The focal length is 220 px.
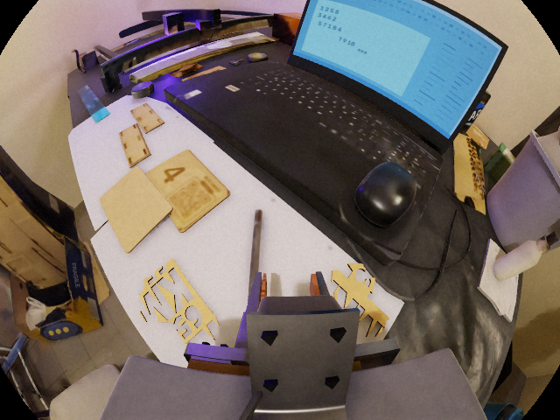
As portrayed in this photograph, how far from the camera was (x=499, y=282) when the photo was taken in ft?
0.645

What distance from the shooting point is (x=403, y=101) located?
304mm

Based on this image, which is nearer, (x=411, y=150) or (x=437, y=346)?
(x=437, y=346)

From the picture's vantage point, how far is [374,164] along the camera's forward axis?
0.258 metres

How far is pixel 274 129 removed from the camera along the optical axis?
273mm

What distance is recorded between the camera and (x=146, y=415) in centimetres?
3.8

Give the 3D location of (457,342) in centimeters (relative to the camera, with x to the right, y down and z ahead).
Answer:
(20.6, 15.4, 16.4)

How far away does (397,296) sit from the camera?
18.9 centimetres

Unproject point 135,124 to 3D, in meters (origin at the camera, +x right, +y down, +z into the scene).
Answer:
(-0.237, -0.140, 0.288)

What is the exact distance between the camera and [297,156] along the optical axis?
250 mm

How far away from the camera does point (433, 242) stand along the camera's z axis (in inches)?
9.07

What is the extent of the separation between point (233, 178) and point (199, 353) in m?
0.203

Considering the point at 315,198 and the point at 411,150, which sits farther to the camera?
the point at 411,150

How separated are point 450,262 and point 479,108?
38.8cm

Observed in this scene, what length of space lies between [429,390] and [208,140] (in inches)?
12.46

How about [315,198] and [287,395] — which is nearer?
[287,395]

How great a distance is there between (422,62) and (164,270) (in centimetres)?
45.6
